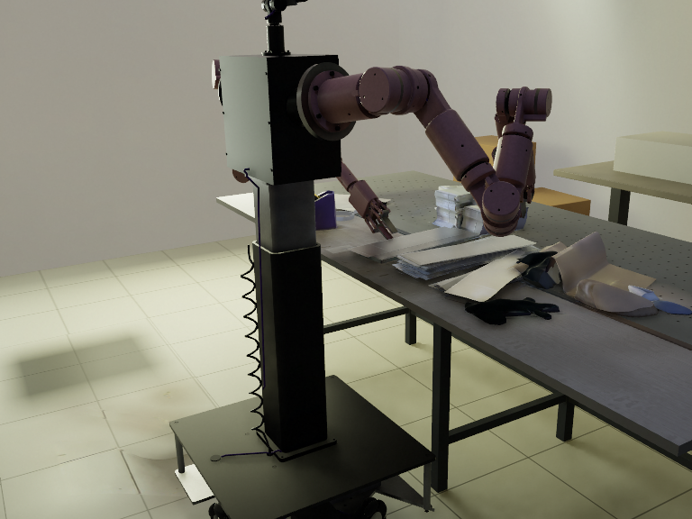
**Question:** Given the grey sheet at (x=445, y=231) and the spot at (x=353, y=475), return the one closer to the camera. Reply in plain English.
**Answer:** When the grey sheet at (x=445, y=231) and the spot at (x=353, y=475) are compared by distance to the camera, the closer is the spot at (x=353, y=475).

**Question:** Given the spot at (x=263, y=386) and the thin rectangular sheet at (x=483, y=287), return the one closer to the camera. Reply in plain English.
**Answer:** When the spot at (x=263, y=386) and the thin rectangular sheet at (x=483, y=287) are compared by distance to the camera, the closer is the thin rectangular sheet at (x=483, y=287).

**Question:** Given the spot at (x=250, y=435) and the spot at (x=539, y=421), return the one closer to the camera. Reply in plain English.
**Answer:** When the spot at (x=250, y=435) and the spot at (x=539, y=421) are compared by distance to the camera, the closer is the spot at (x=250, y=435).

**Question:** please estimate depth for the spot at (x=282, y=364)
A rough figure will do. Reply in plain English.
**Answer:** The estimated depth of the spot at (x=282, y=364) from the camera is 1.8 m.

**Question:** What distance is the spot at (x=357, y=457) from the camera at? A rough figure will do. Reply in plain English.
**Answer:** From the viewpoint of this photo, the spot at (x=357, y=457) is 1.9 m away.

